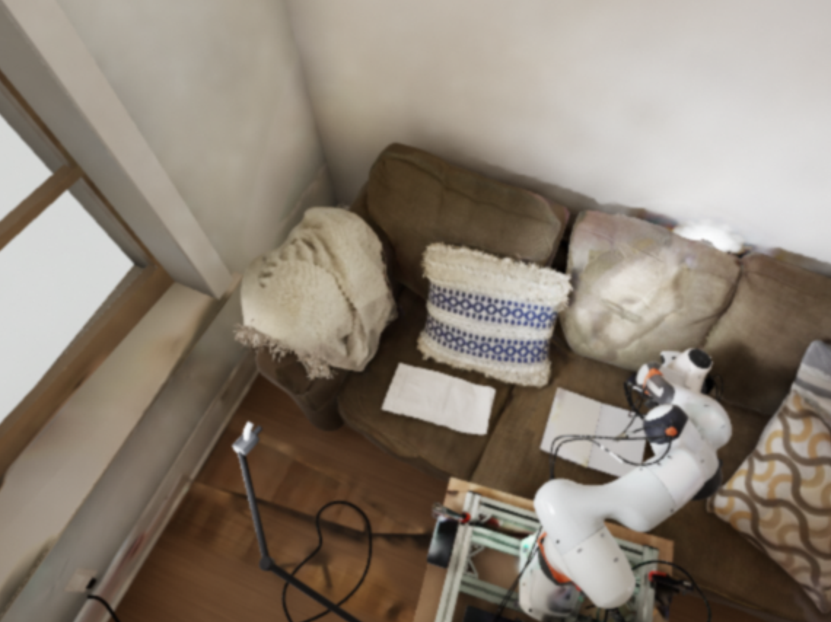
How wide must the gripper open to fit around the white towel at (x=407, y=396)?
approximately 0.17m

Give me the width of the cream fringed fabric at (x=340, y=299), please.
approximately 0.50m

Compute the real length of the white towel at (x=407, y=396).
approximately 0.34m

